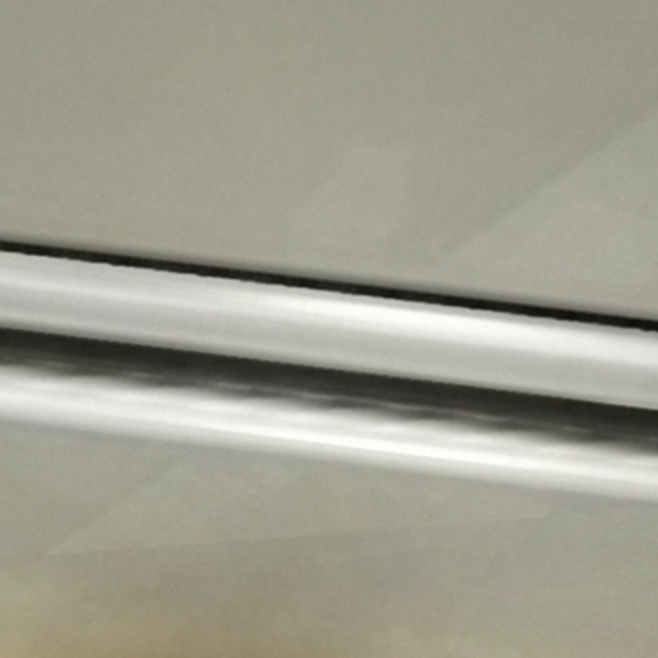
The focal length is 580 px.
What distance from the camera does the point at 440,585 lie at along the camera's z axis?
0.513 ft

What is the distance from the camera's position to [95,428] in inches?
4.88

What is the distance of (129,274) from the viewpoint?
106mm

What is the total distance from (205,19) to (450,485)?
3.91 inches

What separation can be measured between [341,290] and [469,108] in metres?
0.035

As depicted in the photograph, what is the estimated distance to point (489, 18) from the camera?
0.084 meters

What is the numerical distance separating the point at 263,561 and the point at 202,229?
0.316 feet

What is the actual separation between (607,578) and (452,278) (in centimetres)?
10.1

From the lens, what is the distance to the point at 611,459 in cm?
13.3

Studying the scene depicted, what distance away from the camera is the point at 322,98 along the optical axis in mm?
89

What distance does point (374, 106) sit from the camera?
3.53 inches

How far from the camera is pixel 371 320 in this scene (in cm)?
10.8

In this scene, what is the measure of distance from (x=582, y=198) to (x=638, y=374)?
0.119ft

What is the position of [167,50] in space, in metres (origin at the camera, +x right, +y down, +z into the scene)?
(-0.023, -0.037, 0.086)

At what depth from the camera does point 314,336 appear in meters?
0.109

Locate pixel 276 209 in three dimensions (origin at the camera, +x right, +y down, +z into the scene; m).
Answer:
(-0.009, -0.018, 0.099)

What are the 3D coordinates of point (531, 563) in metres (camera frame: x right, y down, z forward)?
(0.052, 0.062, 0.148)
